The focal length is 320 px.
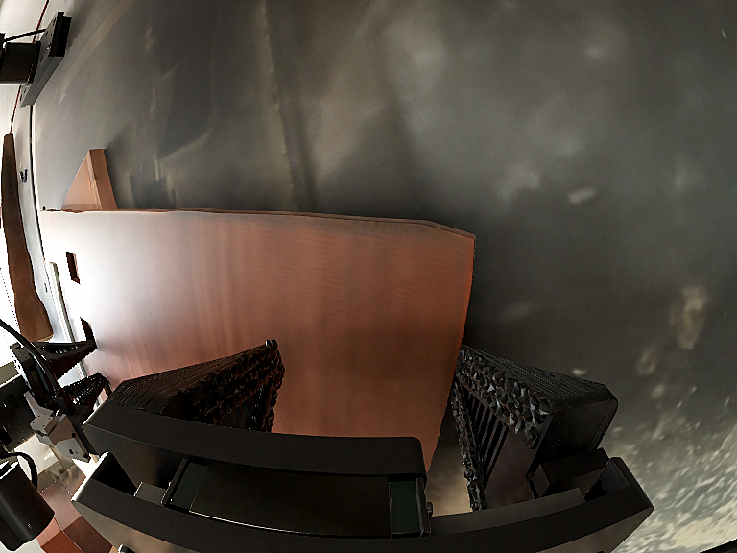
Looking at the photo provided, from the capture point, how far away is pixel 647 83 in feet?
0.26

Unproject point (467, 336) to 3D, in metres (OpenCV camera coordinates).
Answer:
(0.044, 0.027, 0.137)

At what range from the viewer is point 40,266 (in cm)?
35.0

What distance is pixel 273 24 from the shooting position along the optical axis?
0.12 meters

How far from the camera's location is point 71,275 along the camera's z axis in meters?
0.23

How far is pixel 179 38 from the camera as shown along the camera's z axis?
143 millimetres

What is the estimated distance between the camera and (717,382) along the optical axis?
92 millimetres

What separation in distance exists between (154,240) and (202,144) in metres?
0.06

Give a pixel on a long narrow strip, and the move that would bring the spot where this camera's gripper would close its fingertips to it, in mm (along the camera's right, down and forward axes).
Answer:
[64, 319], offset (-359, 17, 126)

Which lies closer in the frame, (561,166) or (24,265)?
(561,166)

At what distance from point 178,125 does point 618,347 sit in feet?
0.88

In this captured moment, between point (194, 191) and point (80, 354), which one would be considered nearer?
point (194, 191)

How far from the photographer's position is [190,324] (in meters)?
0.16

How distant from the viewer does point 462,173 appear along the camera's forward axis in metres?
0.12

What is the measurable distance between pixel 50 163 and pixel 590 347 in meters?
0.56

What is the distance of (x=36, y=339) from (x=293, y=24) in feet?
2.18

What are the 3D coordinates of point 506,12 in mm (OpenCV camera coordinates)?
(56, -106, 90)

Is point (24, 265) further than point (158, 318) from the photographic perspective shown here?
Yes
